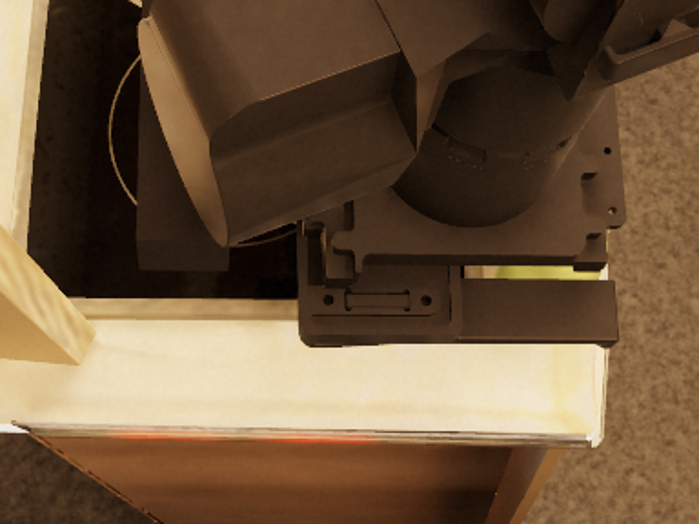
What is the distance between the camera and point [343, 279]? Use a full sentence.
=> The estimated depth of point [343, 279] from the camera is 42.4 cm.
Compared with point [319, 33], is point [403, 384] farther from the camera?
=> Yes
Along the viewing direction, how far away is point [468, 135]? Use a full sentence.
=> The range from the camera to point [468, 135] is 36.8 cm.
need distance point [368, 468] to point [403, 384]
Use a full sentence.
=> The direct distance between point [368, 468] and point [403, 384] works out to 30.9 cm.
